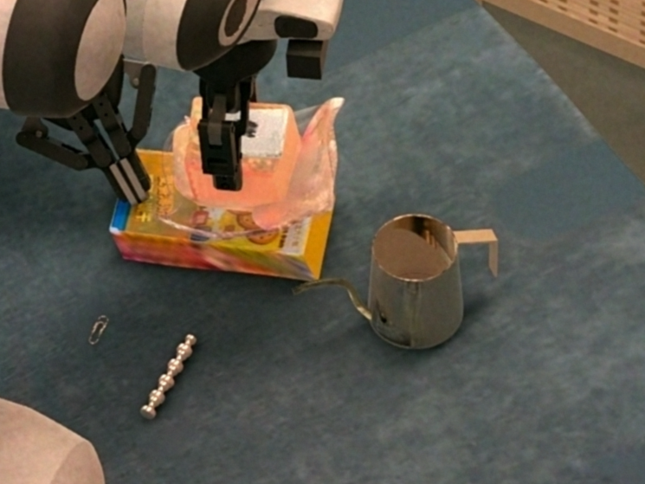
- Which is the more faraway one, point column 297, row 479 or point column 12, row 416?
= point column 297, row 479
- The metal rod at pixel column 177, row 363 to point column 12, row 416, how far? [feet] Digits only.
= 1.7
- What's the camera's distance to the metal container at pixel column 422, row 300? [feet] Digits only.
= 8.6
